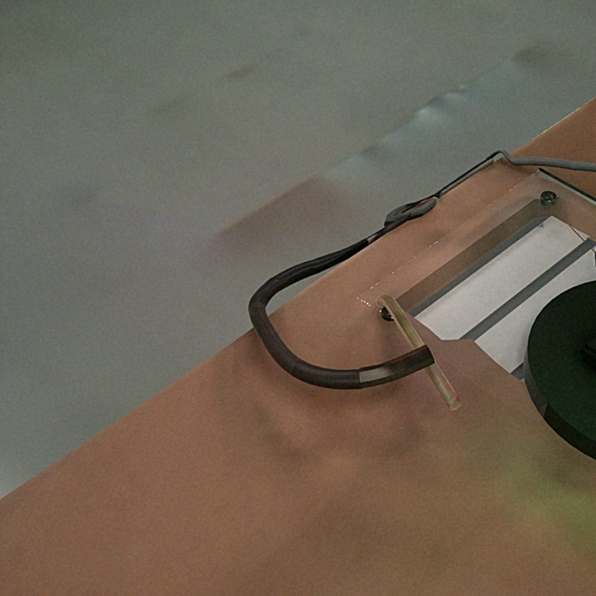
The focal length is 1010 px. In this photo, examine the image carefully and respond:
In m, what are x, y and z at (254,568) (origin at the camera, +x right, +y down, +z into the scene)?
(-0.022, 0.138, 0.515)

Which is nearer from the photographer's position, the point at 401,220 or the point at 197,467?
the point at 197,467

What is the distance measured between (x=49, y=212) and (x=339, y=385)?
1.441 metres

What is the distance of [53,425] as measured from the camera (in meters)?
1.524

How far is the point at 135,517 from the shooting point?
1.764 feet

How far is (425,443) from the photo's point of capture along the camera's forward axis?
571 millimetres

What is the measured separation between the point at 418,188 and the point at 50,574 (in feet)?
4.888

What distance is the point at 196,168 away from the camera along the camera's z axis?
197.1cm

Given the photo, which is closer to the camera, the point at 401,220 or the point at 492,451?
the point at 492,451

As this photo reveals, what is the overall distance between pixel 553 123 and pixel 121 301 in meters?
0.964

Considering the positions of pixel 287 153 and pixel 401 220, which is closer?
pixel 401 220

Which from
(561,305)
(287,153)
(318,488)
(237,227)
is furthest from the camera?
(287,153)

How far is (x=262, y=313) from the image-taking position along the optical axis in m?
0.606

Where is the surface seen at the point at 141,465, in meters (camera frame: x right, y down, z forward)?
(-0.087, 0.093, 0.562)

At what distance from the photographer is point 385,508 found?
540 millimetres

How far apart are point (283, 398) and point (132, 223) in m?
1.310

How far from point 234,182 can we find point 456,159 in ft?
1.441

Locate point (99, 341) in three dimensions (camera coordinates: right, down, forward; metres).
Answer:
(-0.323, 0.071, 1.647)

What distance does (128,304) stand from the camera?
170.6 centimetres

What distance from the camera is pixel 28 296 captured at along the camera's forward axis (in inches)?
67.81

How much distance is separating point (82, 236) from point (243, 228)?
29.2cm

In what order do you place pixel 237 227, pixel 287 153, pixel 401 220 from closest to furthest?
1. pixel 401 220
2. pixel 237 227
3. pixel 287 153

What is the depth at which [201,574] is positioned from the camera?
0.513 meters
